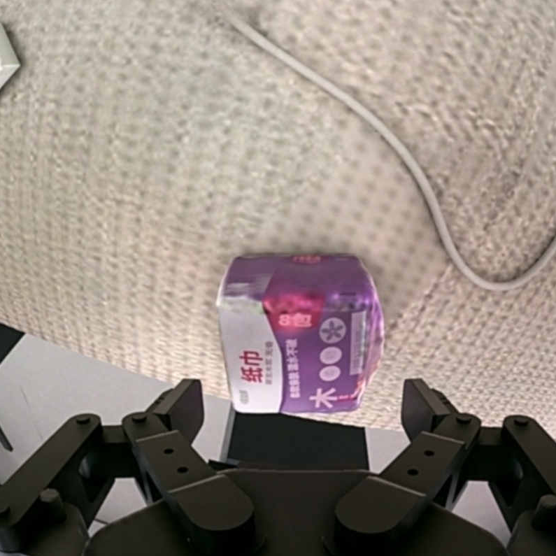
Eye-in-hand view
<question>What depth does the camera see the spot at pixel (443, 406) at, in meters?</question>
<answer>About 0.105 meters.</answer>
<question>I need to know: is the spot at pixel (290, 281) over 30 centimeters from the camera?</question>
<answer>No</answer>
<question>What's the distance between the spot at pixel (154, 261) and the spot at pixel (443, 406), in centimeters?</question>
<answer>Roughly 15.6 centimeters in a straight line.</answer>
